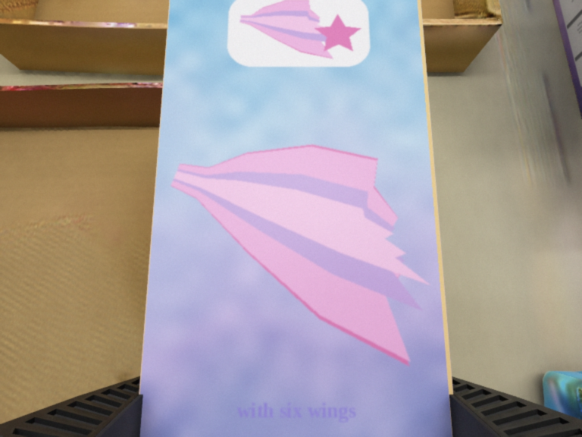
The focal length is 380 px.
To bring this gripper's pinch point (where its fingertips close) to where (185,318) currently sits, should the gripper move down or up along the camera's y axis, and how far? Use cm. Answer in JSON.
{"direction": "up", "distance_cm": 3.5}

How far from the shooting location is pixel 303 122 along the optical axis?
118mm

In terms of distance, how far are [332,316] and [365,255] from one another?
0.79 inches

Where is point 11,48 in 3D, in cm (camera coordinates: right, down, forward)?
(-20.9, -12.7, 28.2)

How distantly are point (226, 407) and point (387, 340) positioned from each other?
0.047 metres

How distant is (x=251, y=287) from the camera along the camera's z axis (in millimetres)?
108

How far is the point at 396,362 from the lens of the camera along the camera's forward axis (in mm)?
104

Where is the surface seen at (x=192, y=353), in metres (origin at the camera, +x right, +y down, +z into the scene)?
(-0.027, 0.037, 0.104)

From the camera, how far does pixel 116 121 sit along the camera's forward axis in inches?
11.23

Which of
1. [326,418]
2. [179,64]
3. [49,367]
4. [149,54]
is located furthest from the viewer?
[149,54]

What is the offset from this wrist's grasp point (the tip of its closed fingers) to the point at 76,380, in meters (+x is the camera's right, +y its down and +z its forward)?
(-0.139, 0.040, 0.110)

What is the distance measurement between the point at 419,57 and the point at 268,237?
77mm

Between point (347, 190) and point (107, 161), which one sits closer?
point (347, 190)

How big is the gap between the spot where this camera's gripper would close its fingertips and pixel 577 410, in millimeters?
178

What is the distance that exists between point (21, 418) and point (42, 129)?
26.6cm

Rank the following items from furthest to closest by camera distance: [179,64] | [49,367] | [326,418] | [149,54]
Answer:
[149,54]
[49,367]
[179,64]
[326,418]

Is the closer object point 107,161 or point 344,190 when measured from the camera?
point 344,190

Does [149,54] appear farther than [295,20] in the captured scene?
Yes

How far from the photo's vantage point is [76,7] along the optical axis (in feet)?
1.053

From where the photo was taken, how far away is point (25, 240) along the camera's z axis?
26.7 centimetres

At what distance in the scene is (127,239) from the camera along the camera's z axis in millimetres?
267

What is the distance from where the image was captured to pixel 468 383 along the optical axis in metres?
0.110

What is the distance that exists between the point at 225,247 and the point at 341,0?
0.300 ft

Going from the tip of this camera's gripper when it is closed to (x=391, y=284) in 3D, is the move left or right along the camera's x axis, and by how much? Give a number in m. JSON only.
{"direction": "right", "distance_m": 0.027}

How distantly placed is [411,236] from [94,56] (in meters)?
0.285

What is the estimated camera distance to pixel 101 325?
0.824 feet

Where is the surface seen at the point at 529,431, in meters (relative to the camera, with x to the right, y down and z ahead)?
(0.053, 0.047, 0.084)
